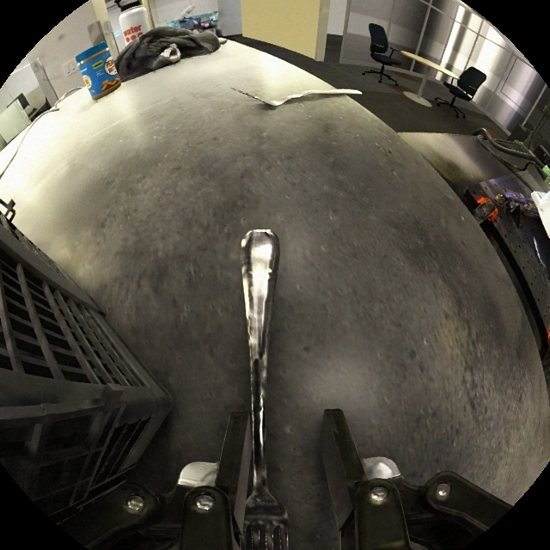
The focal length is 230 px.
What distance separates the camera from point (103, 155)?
0.169 metres

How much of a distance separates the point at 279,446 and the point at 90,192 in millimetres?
230

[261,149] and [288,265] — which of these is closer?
[288,265]

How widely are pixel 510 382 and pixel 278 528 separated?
16.7cm

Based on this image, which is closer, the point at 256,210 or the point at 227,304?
the point at 227,304

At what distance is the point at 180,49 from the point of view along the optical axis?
1.054 feet

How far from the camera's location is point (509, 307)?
0.104 m

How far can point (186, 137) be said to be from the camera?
168mm

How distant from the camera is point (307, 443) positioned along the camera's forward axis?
8.1 centimetres

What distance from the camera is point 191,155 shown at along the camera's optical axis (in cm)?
15.6

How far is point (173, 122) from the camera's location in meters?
0.184

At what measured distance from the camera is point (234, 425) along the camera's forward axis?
0.227ft

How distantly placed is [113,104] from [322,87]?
34.2 cm

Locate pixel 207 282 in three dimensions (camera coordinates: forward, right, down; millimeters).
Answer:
(112, -34, 4)

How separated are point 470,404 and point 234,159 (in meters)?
0.224

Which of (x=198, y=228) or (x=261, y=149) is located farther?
(x=261, y=149)

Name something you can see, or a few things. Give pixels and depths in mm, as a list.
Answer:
- grey cloth (149,54): 283 mm
- silver fork (260,275): 110 mm
- blue lid jar (106,85): 258 mm

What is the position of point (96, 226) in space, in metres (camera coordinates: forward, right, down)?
(0.129, -0.130, -0.035)
